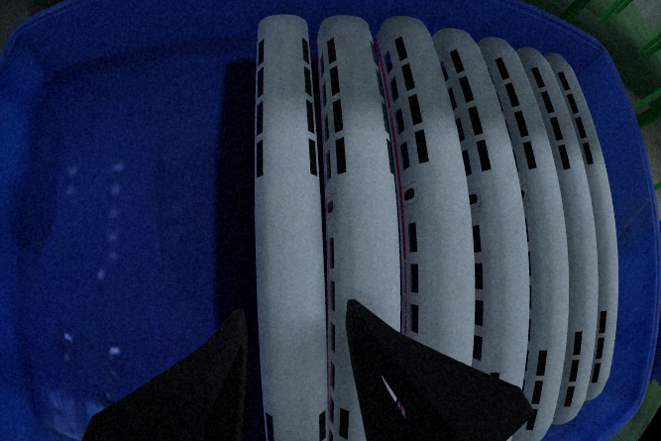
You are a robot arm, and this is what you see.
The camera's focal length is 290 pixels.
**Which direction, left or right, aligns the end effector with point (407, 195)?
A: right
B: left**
A

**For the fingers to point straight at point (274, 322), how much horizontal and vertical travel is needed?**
left by 9 millimetres; down by 9 millimetres

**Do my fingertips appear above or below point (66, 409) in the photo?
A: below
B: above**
B

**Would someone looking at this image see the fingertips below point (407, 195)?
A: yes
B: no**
A

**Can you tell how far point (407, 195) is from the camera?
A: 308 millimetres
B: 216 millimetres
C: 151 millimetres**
C

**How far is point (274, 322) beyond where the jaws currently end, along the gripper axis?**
6 millimetres

